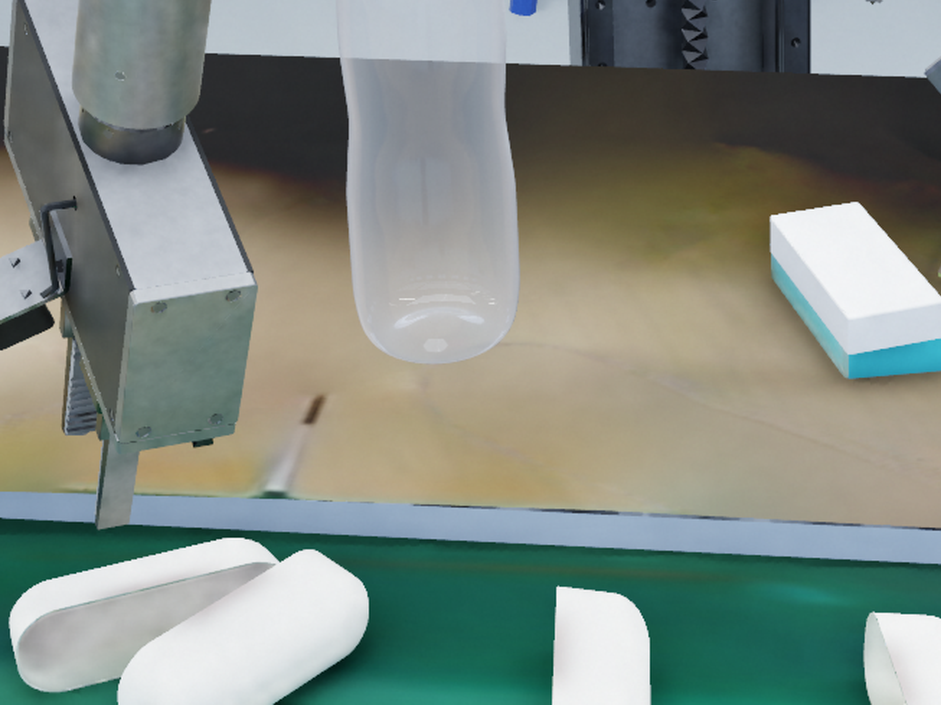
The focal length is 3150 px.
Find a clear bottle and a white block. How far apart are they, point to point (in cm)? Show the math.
Clear bottle: at (458, 227), depth: about 137.1 cm
White block: at (907, 307), depth: about 137.7 cm
Offset across the image: about 19.9 cm
Depth offset = 137.7 - 137.1 = 0.6 cm
Total distance = sqrt(offset across the image^2 + depth offset^2) = sqrt(19.9^2 + 0.6^2) = 19.9 cm
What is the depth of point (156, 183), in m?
1.08
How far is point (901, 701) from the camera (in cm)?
120.3
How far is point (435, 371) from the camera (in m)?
1.40
